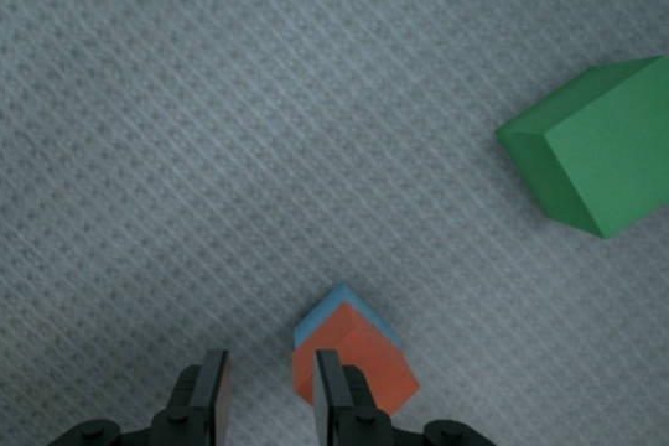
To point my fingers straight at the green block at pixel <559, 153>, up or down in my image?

up

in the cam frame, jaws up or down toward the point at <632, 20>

up

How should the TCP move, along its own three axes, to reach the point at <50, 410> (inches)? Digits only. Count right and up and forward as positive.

-4.6, -2.9, 4.5

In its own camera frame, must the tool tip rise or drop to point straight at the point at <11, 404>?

down

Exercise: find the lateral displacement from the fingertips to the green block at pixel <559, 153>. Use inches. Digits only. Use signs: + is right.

4.4

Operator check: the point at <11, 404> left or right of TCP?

left

